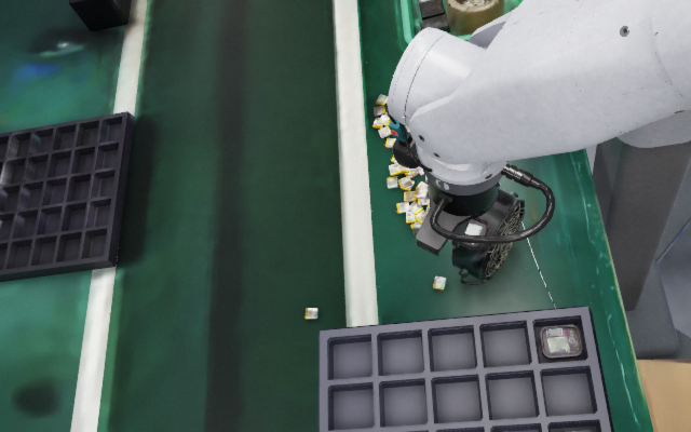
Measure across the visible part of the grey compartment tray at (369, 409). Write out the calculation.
True size ~ 29.6 cm
Opposite edges: (319, 369), (600, 369)
Size in the image = 600 - 319 = 281 px
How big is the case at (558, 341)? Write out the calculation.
True size ~ 4.3 cm
Opposite edges: (541, 343), (582, 340)
Size in the image = sqrt((582 - 541)**2 + (343 - 340)**2) = 41 px
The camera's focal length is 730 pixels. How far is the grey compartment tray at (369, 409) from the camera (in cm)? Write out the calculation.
Distance from the camera = focal length * true size / size in the image = 730 * 29.6 / 281 = 76.9 cm
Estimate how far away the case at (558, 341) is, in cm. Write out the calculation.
Distance from the camera = focal length * true size / size in the image = 730 * 4.3 / 41 = 76.6 cm
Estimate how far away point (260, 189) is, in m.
1.199
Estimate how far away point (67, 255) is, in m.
1.213
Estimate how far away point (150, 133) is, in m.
1.308
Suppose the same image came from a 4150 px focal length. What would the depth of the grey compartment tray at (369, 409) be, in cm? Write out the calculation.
Distance from the camera = focal length * true size / size in the image = 4150 * 29.6 / 281 = 437.2 cm
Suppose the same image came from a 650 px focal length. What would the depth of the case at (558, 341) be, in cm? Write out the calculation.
Distance from the camera = focal length * true size / size in the image = 650 * 4.3 / 41 = 68.2 cm
